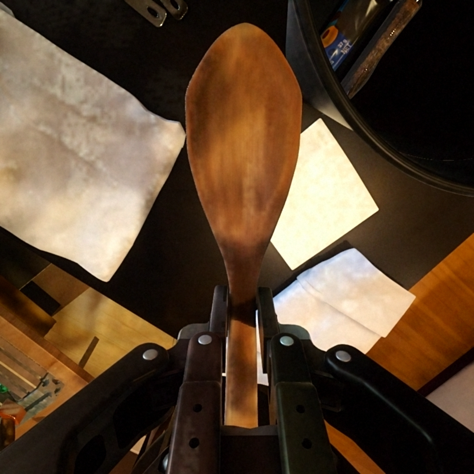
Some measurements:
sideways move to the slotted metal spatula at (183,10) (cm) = 6.7 to the left
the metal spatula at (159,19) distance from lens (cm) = 35.9
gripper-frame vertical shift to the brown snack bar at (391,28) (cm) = 18.6 up
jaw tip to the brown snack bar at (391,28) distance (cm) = 37.6
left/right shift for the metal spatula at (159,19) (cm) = 9.6 to the left
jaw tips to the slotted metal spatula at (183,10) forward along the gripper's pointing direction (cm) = 30.1
